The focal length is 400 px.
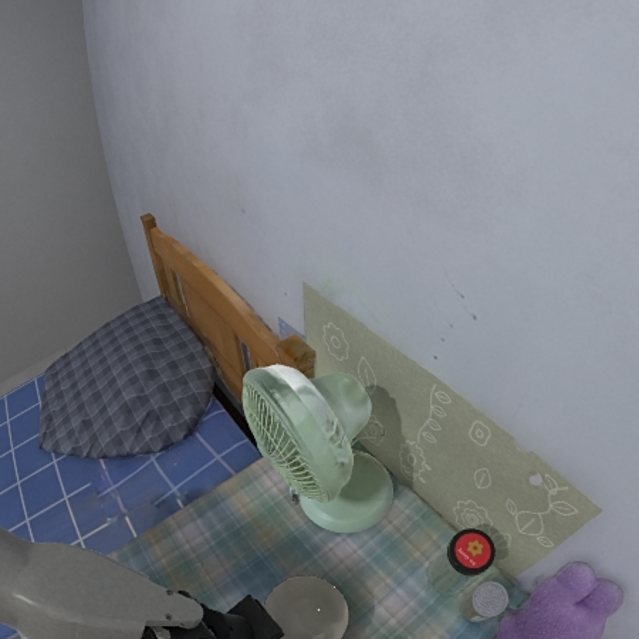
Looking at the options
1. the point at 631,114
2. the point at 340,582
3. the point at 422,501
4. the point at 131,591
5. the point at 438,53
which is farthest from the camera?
the point at 422,501

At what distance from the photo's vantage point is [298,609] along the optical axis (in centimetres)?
52.1

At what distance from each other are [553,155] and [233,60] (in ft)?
1.918

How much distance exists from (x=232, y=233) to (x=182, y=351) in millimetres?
577

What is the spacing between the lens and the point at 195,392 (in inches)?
48.11

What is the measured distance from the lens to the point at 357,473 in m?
0.714

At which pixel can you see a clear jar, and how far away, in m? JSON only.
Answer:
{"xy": [450, 585], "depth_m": 0.497}

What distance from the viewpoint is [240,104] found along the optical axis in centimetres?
66.4

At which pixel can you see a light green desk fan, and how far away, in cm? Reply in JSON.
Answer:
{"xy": [325, 412], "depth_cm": 48.6}

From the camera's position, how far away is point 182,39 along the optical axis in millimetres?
726

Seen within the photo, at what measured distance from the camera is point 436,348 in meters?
0.533

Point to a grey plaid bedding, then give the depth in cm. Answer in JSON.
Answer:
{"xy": [171, 377], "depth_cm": 122.8}

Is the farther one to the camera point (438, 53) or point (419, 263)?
point (419, 263)

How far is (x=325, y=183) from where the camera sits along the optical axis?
579mm

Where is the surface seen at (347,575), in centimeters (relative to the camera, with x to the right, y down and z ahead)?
(4.6, 43.5, 57.8)

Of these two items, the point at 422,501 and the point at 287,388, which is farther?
the point at 422,501

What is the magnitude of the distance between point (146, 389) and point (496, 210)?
1.145 metres

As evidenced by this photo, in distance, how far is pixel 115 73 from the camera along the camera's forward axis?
119.6 centimetres

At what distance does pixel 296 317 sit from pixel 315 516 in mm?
398

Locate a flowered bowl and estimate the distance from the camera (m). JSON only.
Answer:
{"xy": [323, 607], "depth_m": 0.521}

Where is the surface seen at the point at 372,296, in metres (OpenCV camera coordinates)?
(0.080, -0.036, 0.601)
